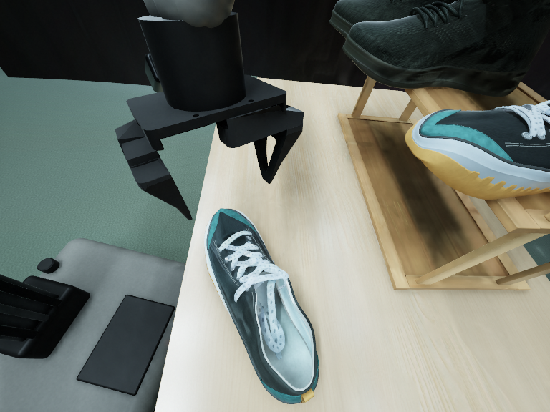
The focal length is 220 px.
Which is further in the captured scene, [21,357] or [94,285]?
[94,285]

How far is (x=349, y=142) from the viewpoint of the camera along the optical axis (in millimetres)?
524

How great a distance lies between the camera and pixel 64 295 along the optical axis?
0.55 m

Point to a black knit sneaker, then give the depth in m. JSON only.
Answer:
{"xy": [469, 61], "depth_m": 0.295}

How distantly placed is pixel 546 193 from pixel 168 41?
34.4cm

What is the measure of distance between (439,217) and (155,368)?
0.74m

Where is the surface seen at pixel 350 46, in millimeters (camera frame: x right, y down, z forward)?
(101, -213, 292)

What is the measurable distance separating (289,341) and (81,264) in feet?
2.44

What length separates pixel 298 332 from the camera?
269 mm

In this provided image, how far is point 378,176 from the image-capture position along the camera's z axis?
0.47m

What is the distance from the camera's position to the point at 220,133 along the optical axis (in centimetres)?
16.1

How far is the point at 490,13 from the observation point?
0.26 metres

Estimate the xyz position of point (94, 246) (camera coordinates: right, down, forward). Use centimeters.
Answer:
(-58.9, 13.2, 71.3)

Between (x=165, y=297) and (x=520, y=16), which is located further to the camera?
(x=165, y=297)

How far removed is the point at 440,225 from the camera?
0.41m

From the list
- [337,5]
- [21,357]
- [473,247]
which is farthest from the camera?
[21,357]

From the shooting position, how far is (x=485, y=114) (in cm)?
18.2

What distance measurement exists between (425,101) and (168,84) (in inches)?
12.57
